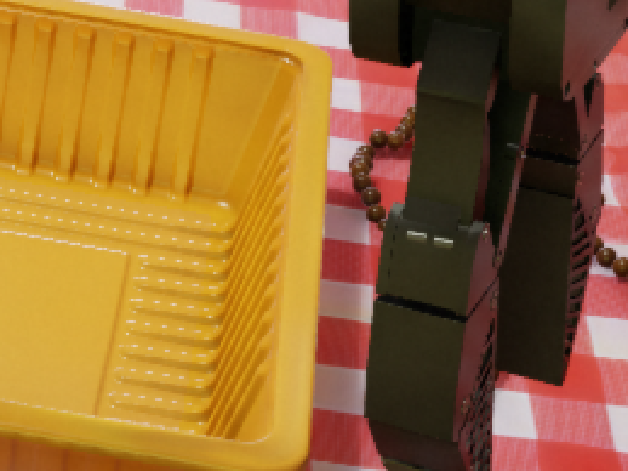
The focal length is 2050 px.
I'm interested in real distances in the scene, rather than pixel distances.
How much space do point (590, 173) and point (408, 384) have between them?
105 mm

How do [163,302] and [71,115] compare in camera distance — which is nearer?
[163,302]

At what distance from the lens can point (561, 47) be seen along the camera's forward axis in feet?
1.57

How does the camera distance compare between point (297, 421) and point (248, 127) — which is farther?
point (248, 127)

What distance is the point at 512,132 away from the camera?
1.693ft

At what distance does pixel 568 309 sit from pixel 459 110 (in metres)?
0.12

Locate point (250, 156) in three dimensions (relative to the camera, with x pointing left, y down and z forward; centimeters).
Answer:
(2.4, -3.0, 77.6)

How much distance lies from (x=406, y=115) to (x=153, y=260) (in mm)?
155

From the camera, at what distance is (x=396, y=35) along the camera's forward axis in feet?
1.63

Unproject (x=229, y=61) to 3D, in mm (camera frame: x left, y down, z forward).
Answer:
(32, -65, 767)

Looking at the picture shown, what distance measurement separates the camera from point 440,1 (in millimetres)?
489

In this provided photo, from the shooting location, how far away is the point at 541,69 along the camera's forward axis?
484 mm

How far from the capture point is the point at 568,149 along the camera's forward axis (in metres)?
0.58

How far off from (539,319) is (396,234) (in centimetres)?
10.6

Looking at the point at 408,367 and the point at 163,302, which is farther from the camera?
the point at 163,302

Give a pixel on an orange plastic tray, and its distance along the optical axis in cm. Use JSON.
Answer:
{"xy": [18, 282], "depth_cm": 71.5}

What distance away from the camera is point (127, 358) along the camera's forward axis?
27.22 inches

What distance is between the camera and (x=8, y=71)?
0.77 meters
